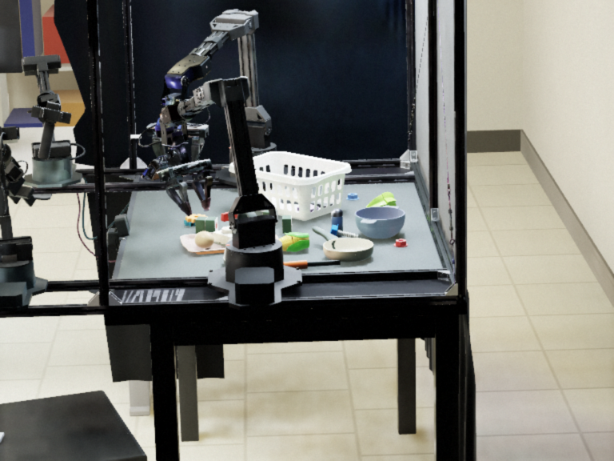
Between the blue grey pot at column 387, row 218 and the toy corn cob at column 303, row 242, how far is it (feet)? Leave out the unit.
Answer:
0.9
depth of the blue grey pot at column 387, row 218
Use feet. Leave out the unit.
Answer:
15.0
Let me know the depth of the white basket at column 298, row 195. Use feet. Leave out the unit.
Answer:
15.2
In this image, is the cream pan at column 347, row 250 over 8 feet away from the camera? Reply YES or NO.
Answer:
YES
